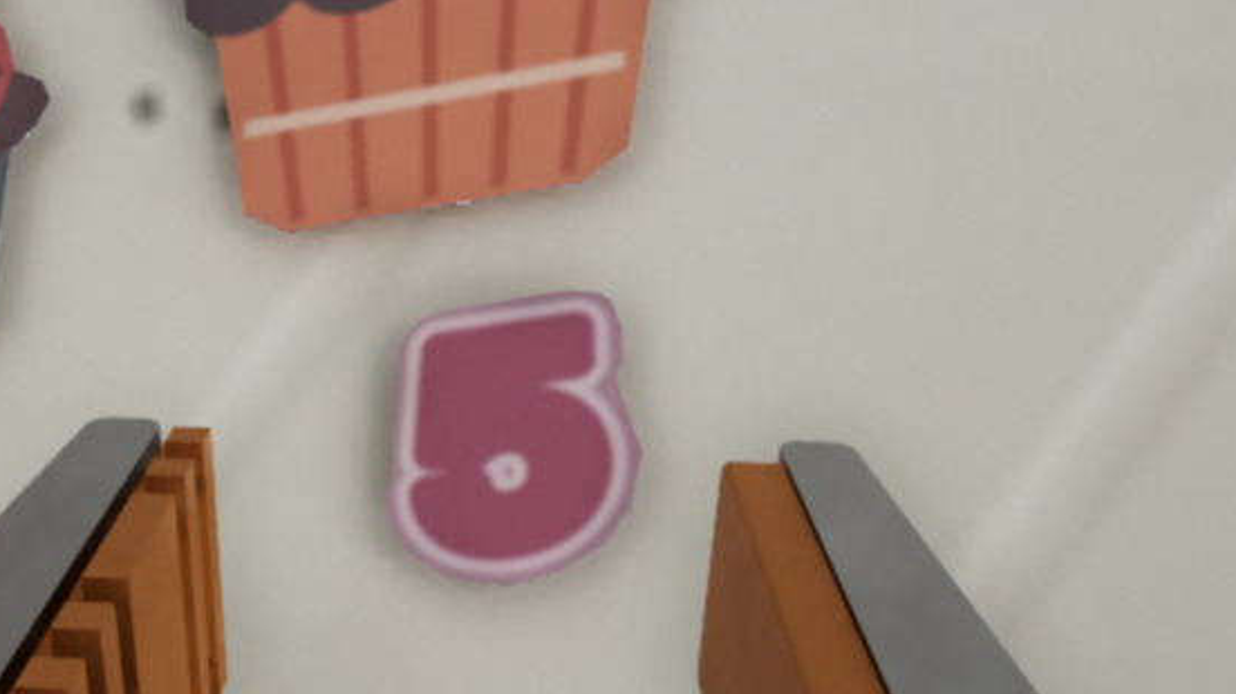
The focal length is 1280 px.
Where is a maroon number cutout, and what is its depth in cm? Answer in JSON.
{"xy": [556, 444], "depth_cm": 10.5}
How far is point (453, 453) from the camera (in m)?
0.11
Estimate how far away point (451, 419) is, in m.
0.11
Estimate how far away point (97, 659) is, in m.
0.05
